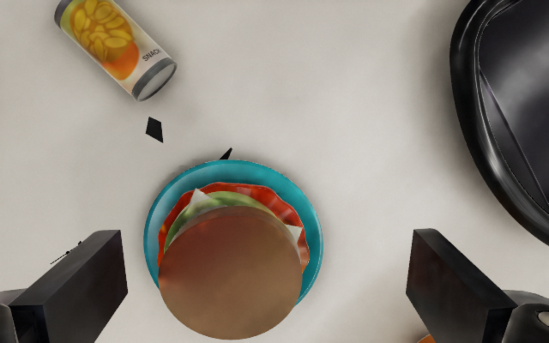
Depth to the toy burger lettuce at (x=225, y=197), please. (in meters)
The toy burger lettuce at (x=225, y=197) sits about 0.175 m away.

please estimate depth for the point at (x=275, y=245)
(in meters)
Its depth is about 0.165 m.

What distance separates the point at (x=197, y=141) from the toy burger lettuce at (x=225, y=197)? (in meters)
Just about 0.044 m.

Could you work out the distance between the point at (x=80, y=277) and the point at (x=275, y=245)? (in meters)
That's roughly 0.095 m.

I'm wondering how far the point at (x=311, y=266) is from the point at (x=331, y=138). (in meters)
I get 0.075 m.

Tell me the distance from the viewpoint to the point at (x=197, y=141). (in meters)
It's 0.202 m away.

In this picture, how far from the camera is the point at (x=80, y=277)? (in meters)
The camera is 0.082 m from the point at (x=80, y=277).

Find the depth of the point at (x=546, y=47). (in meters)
Maybe 0.204 m.

